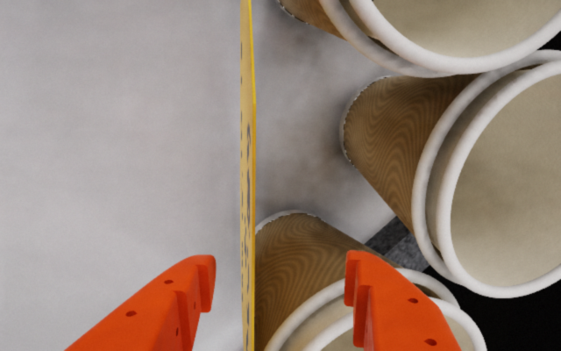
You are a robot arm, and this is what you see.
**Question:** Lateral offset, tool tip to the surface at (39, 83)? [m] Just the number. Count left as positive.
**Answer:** +0.098

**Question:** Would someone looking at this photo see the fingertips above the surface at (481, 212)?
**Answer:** no

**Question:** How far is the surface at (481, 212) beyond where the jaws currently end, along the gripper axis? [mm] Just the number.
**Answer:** 80

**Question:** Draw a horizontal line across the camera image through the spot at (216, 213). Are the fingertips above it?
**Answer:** no

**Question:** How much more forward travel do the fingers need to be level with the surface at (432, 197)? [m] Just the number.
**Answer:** 0.036

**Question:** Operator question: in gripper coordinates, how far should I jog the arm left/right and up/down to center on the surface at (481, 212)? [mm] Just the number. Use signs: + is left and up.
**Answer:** -87, -28

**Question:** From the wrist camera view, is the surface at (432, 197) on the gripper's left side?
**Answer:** no

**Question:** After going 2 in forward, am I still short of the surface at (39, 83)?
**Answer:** yes

